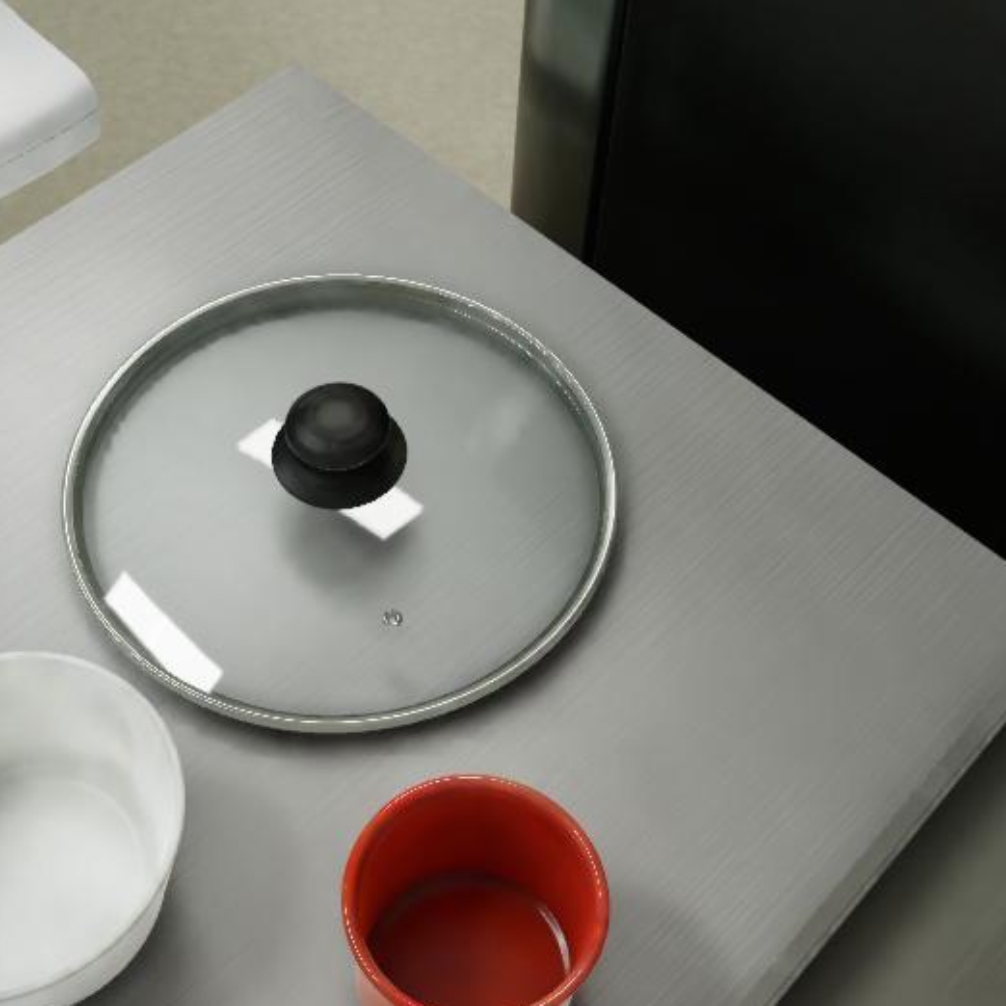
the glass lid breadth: 0.247 metres
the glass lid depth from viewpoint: 0.665 metres
